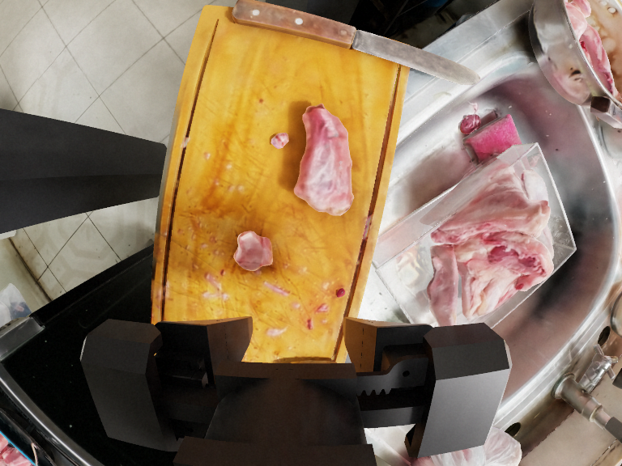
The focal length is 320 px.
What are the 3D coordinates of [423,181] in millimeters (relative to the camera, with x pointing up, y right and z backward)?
(68, 150, -407)

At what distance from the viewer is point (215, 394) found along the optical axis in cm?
12.1

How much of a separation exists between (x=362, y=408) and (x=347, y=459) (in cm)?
5.4

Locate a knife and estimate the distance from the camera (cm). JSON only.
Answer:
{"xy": [260, 19], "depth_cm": 21.0}

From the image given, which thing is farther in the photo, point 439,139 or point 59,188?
point 59,188

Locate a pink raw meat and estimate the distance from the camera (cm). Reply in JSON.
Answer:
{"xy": [445, 290], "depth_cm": 39.9}

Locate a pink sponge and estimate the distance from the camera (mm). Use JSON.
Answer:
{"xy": [494, 134], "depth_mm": 369}

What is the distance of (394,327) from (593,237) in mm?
465

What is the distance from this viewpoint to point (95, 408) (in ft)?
1.206

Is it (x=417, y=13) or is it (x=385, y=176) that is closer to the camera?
(x=385, y=176)

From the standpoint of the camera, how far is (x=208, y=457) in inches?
2.42

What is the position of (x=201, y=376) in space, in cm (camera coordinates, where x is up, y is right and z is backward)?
(-6.3, -4.8, -12.6)

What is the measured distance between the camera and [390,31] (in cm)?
102.9

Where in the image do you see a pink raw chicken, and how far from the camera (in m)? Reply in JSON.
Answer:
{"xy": [498, 237], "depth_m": 0.314}

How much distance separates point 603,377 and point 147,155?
1.131m

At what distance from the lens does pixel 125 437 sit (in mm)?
110

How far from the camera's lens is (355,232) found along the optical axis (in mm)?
258

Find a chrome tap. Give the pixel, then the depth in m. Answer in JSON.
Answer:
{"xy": [571, 391], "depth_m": 0.302}

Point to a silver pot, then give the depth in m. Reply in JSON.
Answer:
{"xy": [555, 45], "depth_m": 0.206}

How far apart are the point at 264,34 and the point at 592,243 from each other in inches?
20.76

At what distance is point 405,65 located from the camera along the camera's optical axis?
237mm

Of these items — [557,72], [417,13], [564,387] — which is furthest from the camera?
[417,13]

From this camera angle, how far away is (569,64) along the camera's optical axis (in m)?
0.203
